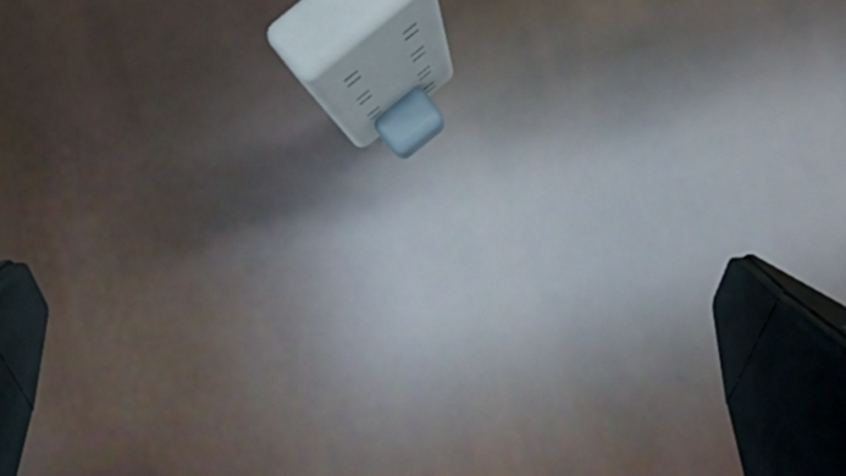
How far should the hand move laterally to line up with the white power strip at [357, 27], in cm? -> Left by 1.6 cm
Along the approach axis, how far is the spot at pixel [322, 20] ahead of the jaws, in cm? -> Around 28.0 cm
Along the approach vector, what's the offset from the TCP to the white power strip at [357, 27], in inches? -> Around 10.9 in
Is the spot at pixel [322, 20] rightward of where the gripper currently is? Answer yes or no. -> No
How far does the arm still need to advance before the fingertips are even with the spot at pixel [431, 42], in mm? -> Around 334 mm
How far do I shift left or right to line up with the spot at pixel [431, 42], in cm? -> Right by 1.7 cm
